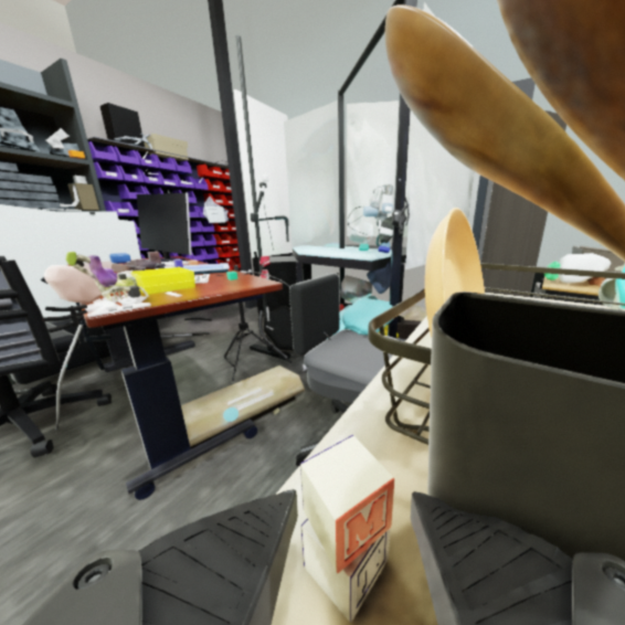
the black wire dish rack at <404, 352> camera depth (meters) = 0.14
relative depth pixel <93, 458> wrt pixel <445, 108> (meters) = 1.32
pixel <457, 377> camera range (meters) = 0.07
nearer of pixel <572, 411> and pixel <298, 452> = pixel <572, 411>
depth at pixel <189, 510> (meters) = 1.08
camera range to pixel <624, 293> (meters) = 0.34
